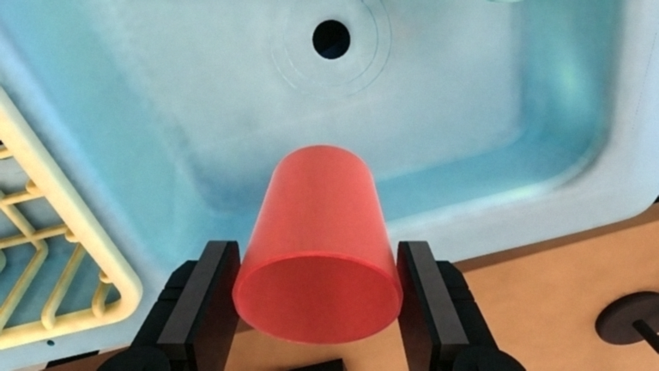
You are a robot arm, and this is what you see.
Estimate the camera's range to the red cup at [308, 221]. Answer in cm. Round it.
Approx. 10 cm
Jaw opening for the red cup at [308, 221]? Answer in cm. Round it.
Approx. 4 cm
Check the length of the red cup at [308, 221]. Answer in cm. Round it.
Approx. 6 cm
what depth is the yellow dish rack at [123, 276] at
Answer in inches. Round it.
Approx. 7 in
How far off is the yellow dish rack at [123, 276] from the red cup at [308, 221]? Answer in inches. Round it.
Approx. 5 in
